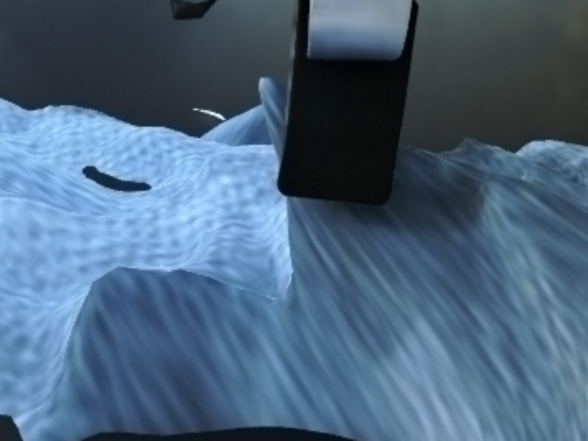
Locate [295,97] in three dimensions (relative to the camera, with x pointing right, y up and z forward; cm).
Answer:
(0.0, 2.2, 14.1)

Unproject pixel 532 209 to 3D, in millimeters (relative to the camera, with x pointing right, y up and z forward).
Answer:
(44, 2, 152)

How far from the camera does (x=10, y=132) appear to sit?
280mm

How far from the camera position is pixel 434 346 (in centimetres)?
15.1

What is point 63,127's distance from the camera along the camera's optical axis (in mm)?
279

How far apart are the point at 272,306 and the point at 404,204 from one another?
0.112 feet

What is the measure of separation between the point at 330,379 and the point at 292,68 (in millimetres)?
62

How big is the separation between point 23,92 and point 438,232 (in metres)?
0.230

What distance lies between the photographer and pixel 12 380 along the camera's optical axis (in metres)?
0.159

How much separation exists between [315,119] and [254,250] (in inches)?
2.24

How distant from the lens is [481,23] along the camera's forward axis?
19.43 inches

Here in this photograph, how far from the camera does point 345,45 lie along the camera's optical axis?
0.424 feet

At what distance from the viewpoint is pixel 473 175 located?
0.250 metres

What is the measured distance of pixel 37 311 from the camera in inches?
6.87

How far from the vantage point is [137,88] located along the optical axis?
340 millimetres

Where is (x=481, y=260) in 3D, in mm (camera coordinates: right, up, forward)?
(34, -7, 152)
